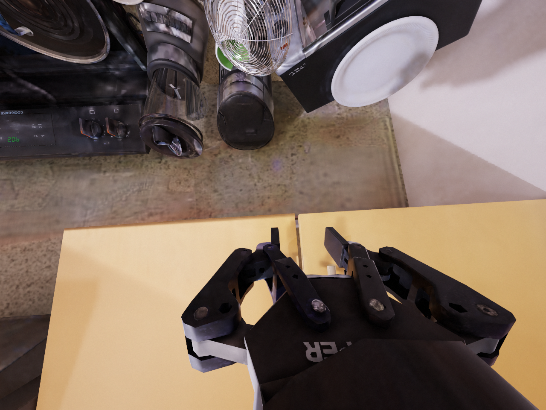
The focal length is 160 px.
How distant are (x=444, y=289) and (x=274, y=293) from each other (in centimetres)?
8.8

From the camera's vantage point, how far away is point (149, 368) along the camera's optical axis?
0.813ft

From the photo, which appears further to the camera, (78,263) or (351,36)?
(351,36)

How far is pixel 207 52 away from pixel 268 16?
0.844ft

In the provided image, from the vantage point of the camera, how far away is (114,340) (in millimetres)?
254

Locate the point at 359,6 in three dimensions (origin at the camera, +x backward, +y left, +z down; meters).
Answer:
(-0.308, -0.162, -0.370)

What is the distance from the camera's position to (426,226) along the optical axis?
275mm

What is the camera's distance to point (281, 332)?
0.211ft

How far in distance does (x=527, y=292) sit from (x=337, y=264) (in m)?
0.374

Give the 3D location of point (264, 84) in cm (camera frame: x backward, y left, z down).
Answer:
(-40.3, 2.1, -29.4)

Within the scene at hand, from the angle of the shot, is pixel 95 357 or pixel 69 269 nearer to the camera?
pixel 95 357

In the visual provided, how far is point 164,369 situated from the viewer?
24.8 cm

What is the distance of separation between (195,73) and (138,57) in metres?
0.194

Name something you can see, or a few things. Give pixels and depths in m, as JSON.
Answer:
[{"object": "white plate", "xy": [393, 48], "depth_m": 0.374}, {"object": "round wire utensil", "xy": [213, 28], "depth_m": 0.274}, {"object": "blender", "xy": [165, 92], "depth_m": 0.415}]

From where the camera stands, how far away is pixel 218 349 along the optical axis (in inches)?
2.67

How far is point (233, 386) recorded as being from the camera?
0.800 feet

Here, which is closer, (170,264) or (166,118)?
(170,264)

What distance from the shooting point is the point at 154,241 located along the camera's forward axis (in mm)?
280
